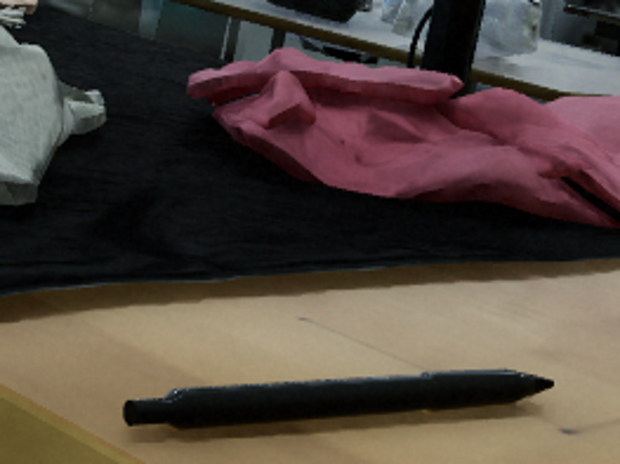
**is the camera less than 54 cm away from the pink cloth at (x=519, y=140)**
Nope

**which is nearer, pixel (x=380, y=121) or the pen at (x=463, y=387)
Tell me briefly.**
Closer: the pen at (x=463, y=387)

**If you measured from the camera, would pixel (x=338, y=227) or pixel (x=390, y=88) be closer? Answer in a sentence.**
Pixel (x=338, y=227) sits closer.

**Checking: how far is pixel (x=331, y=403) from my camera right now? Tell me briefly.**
40.8 cm, roughly.

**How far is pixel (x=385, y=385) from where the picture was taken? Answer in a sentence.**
The depth is 42.1 cm.

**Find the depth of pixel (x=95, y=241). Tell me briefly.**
Looks like 53.2 cm.

